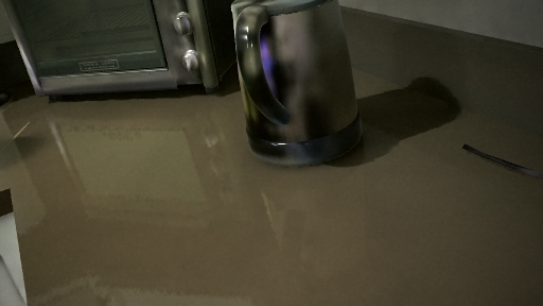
Q1. Estimate depth: the surface at [337, 27]. Answer in a sentence.
A1. It's about 66.7 cm away.

Q2. Estimate depth: the surface at [441, 244]. Answer in a sentence.
A2. It's about 53.0 cm away.

Q3. Estimate depth: the silver electric kettle at pixel [277, 48]. Answer in a sentence.
A3. It's about 64.6 cm away.

Q4. Estimate depth: the surface at [250, 77]. Answer in a sentence.
A4. It's about 61.6 cm away.

